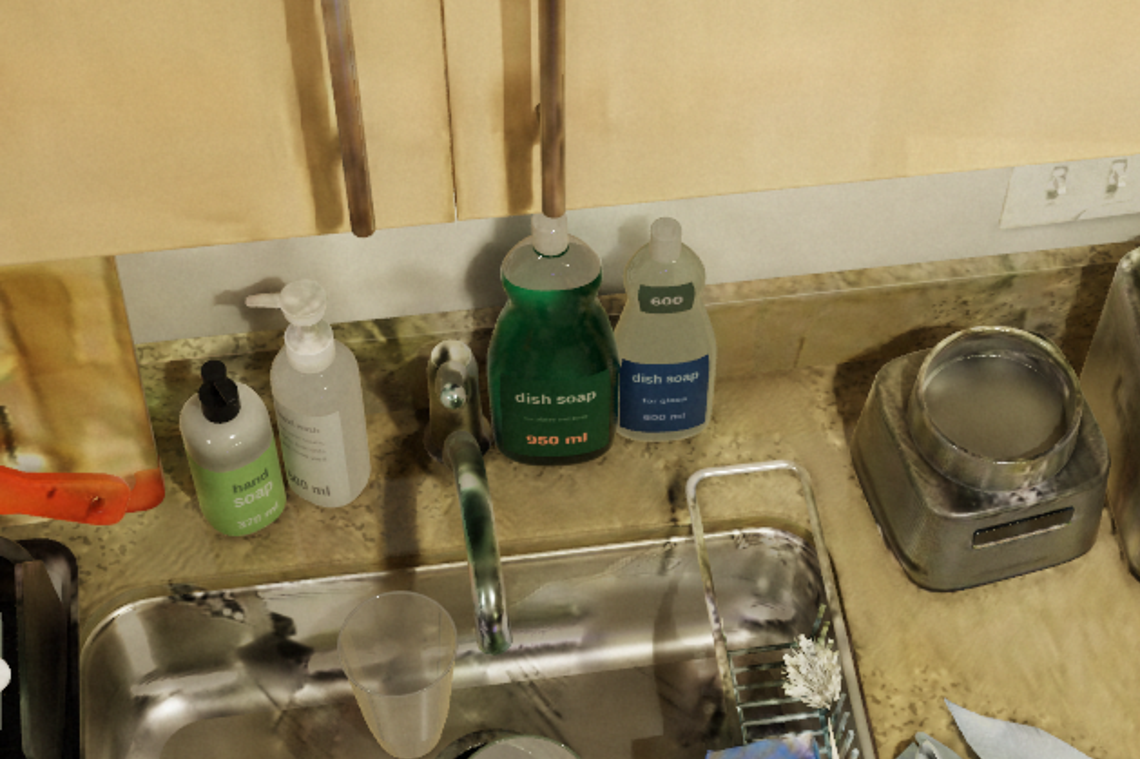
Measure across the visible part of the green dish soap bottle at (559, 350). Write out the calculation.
Real size ≈ 9.5 cm
Edge pixels: (487, 350), (618, 350)
Apparent size = 618 − 487 = 131 px
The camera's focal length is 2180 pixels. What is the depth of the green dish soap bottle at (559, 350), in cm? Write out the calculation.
Distance = focal length × real size ÷ apparent size = 2180 × 9.5 ÷ 131 = 158.1 cm
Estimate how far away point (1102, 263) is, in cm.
171.1
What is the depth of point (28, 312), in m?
1.390
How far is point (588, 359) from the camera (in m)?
1.584
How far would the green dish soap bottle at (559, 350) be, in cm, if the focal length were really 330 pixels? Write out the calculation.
Distance = focal length × real size ÷ apparent size = 330 × 9.5 ÷ 131 = 23.9 cm
